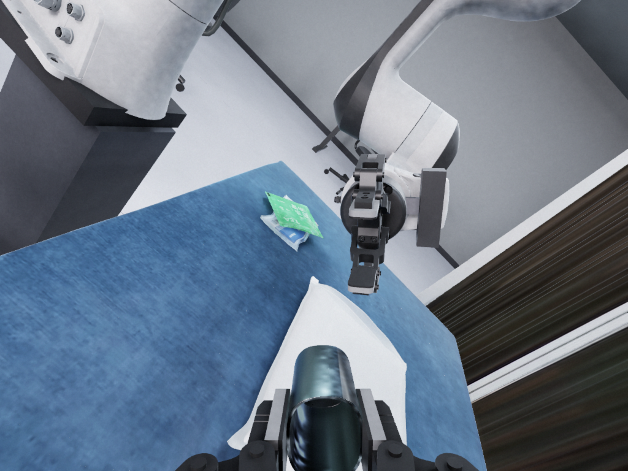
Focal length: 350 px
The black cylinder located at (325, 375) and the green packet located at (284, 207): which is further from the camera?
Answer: The green packet
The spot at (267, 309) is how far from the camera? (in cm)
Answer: 41.1cm
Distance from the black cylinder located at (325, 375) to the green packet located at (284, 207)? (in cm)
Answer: 45.7cm
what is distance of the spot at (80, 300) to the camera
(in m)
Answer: 0.263m
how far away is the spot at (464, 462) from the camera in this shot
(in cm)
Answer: 11.5cm
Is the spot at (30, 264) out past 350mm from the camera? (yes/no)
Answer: No
